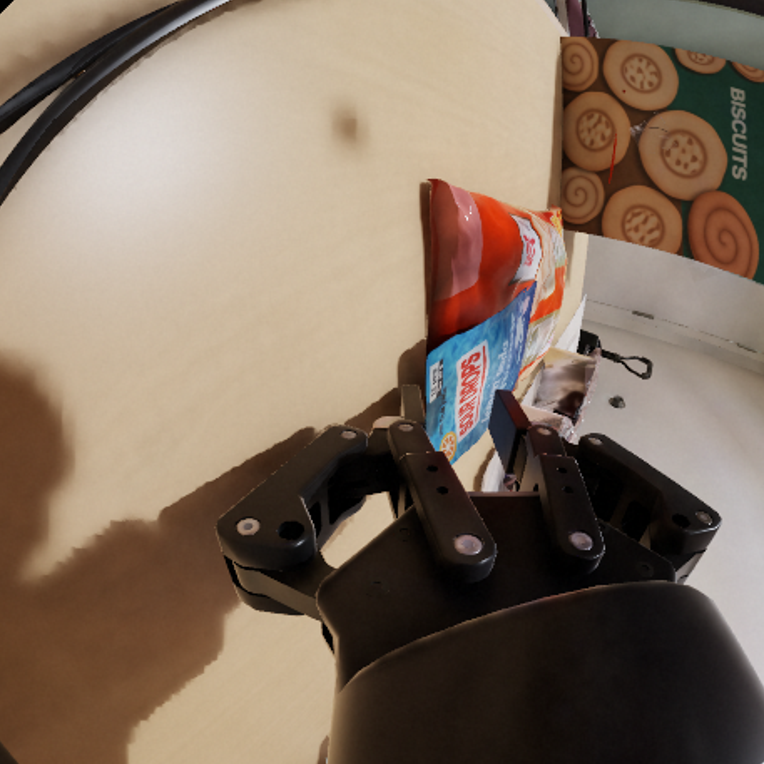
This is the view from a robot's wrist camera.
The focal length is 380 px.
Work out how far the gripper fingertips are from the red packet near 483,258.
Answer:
6.9cm
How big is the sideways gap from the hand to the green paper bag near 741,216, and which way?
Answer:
27.7cm to the right
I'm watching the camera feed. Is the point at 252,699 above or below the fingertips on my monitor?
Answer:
below
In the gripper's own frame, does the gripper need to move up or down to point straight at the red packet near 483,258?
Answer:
up
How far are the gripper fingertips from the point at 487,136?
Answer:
14.8cm
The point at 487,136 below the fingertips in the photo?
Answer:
no
